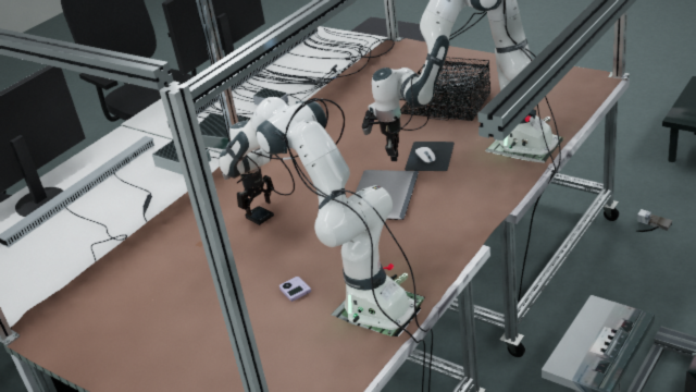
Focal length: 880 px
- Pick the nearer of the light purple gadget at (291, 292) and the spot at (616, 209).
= light purple gadget at (291, 292)
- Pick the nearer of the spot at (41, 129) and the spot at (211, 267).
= spot at (211, 267)
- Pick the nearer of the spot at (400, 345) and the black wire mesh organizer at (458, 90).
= spot at (400, 345)
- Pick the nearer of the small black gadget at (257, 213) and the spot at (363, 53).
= small black gadget at (257, 213)
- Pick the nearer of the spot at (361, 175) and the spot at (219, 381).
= spot at (219, 381)
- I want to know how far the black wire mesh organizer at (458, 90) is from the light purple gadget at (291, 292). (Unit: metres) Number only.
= 1.21
